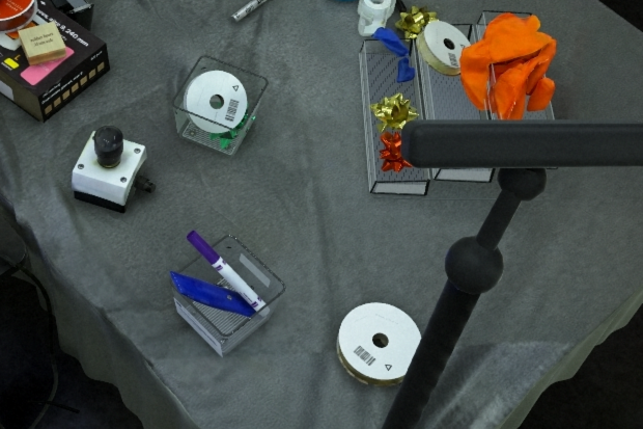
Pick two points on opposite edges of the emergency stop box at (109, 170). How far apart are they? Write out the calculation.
Real span ≈ 10.2 cm
Edges: (80, 155), (152, 192)
Span in the image = √((152 - 80)² + (192 - 155)²) = 81 px
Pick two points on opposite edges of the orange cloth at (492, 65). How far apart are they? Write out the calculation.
Real span ≈ 11.6 cm
Edges: (459, 64), (547, 67)
Span in the image = √((547 - 459)² + (67 - 64)²) = 88 px
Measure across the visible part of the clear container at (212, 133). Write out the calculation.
Real span ≈ 11.6 cm
Edges: (199, 145), (231, 64)
Span in the image = √((231 - 199)² + (145 - 64)²) = 87 px
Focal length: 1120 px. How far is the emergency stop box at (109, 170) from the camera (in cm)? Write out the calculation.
Depth = focal length × real span / span in the image = 1120 × 10.2 / 81 = 141.0 cm
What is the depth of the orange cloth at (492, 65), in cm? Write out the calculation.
Depth = focal length × real span / span in the image = 1120 × 11.6 / 88 = 147.6 cm
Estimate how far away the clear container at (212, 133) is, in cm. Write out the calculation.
Depth = focal length × real span / span in the image = 1120 × 11.6 / 87 = 149.3 cm
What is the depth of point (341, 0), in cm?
169.8
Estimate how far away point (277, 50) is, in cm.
163.0
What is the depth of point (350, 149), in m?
1.528
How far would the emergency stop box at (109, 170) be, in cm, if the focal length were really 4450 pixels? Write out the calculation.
Depth = focal length × real span / span in the image = 4450 × 10.2 / 81 = 560.4 cm
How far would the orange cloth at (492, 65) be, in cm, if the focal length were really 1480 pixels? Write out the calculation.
Depth = focal length × real span / span in the image = 1480 × 11.6 / 88 = 195.1 cm
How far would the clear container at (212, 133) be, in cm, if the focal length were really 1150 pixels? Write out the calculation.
Depth = focal length × real span / span in the image = 1150 × 11.6 / 87 = 153.3 cm
